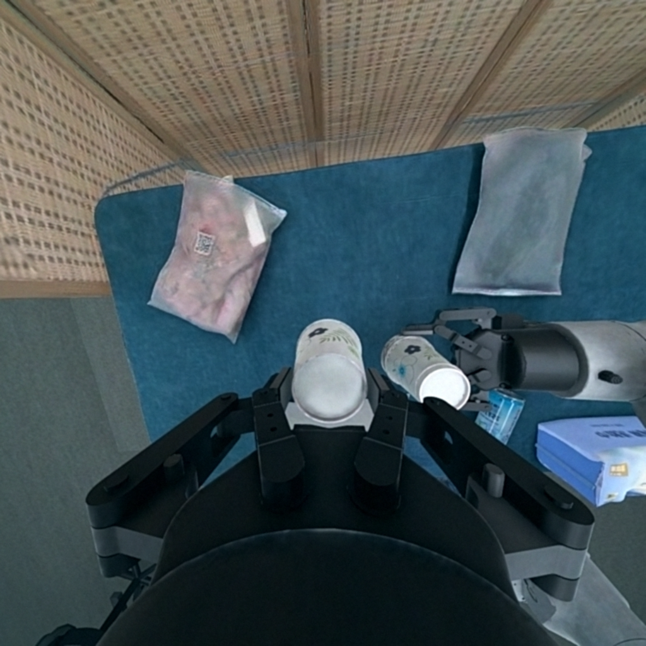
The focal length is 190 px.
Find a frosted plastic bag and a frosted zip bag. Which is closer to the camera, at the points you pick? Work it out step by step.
Frosted plastic bag: pixel (523, 183), depth ≈ 31.1 cm
Frosted zip bag: pixel (190, 281), depth ≈ 34.5 cm
Depths: 31.1 < 34.5
Answer: frosted plastic bag
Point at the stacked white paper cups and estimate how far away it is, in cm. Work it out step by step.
Position in the image: (325, 352)
Edge pixels: (292, 377), (363, 365)
Size in the image = √((363 − 292)² + (377 − 365)²) = 72 px
True size ≈ 5.0 cm
Distance from the camera = focal length × true size ÷ size in the image = 190 × 5.0 ÷ 72 = 13.2 cm
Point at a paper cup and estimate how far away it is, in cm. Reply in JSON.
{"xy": [402, 356], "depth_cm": 23.7}
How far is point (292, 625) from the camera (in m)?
0.02
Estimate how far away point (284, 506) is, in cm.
5.0
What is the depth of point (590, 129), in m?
0.71
